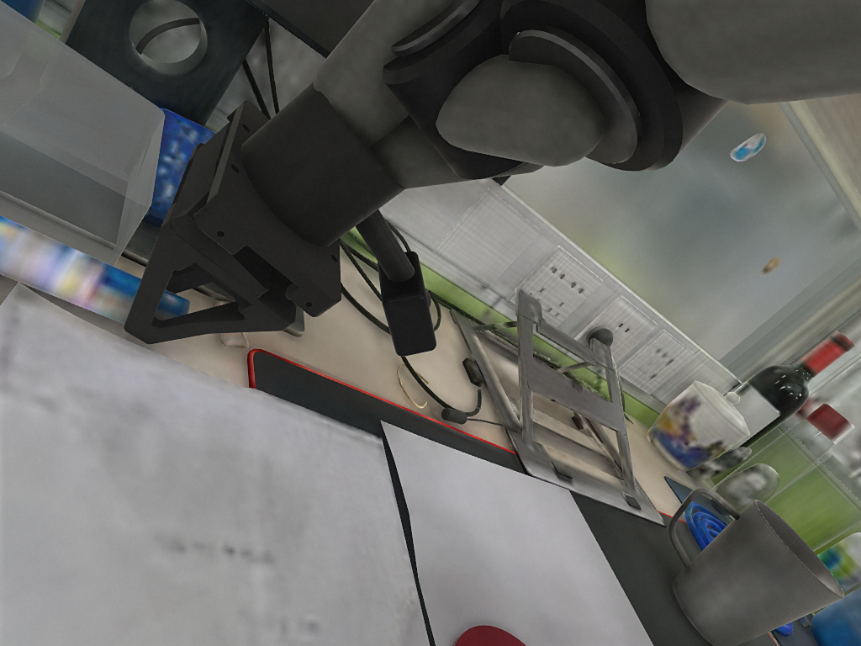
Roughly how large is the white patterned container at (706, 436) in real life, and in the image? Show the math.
True size ≈ 10.4 cm
Opposite edges: (666, 461), (717, 410)
Apparent size = √((717 - 666)² + (461 - 410)²) = 72 px
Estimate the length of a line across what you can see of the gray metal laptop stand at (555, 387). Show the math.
True size ≈ 22.6 cm
Opposite edges: (514, 298), (612, 508)
Apparent size = √((612 - 514)² + (508 - 298)²) = 232 px
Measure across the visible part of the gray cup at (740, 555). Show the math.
True size ≈ 11.6 cm
Opposite edges: (672, 587), (794, 531)
Apparent size = √((794 - 672)² + (587 - 531)²) = 134 px
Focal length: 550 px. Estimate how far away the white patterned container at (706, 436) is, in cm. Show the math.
Depth = focal length × true size / apparent size = 550 × 10.4 / 72 = 79.4 cm
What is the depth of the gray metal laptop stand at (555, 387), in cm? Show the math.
Depth = focal length × true size / apparent size = 550 × 22.6 / 232 = 53.6 cm
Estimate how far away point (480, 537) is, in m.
0.34
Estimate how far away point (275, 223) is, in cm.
21.9
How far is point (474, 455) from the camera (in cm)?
41.3
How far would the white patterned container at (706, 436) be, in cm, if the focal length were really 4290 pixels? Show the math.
Depth = focal length × true size / apparent size = 4290 × 10.4 / 72 = 619.7 cm
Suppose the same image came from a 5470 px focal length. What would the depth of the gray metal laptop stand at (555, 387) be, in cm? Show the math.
Depth = focal length × true size / apparent size = 5470 × 22.6 / 232 = 532.9 cm
